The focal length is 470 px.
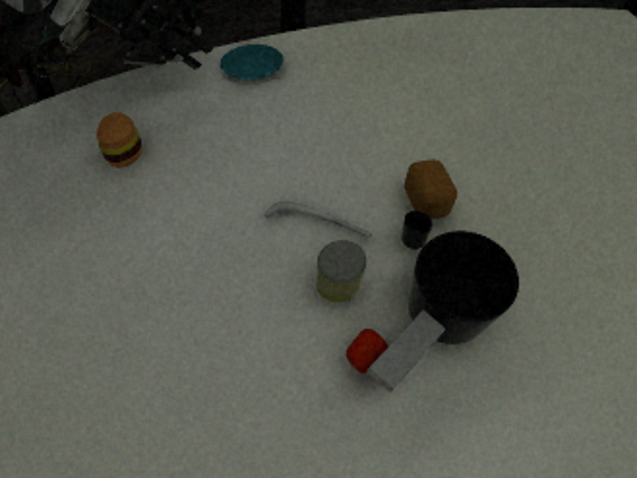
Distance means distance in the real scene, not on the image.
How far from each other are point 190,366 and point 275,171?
0.833 feet

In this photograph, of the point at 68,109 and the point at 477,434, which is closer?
the point at 477,434

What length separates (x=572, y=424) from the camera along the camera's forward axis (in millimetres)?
391

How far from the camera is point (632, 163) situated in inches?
23.79

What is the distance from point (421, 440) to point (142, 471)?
253 millimetres

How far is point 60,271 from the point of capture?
47.2 cm

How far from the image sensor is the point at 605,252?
0.51 metres

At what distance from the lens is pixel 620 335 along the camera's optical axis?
17.55 inches

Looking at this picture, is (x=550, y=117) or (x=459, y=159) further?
(x=550, y=117)

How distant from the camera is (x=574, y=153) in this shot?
60.4 cm

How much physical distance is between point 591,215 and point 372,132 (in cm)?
31.0

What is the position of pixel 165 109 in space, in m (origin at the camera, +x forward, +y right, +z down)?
(0.622, -0.215, -0.185)

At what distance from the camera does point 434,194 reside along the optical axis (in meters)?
0.48

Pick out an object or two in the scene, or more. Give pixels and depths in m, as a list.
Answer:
- black container [463, 283]: 0.474 m
- blue dish [242, 60]: 0.684 m
- toy burger [117, 149]: 0.531 m

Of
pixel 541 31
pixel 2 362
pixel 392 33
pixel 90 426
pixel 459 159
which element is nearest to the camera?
pixel 90 426

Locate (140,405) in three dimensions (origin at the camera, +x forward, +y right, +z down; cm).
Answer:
(39.6, -16.7, 15.3)

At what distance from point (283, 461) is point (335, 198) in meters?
0.29

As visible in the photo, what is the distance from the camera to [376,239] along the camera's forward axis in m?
0.51
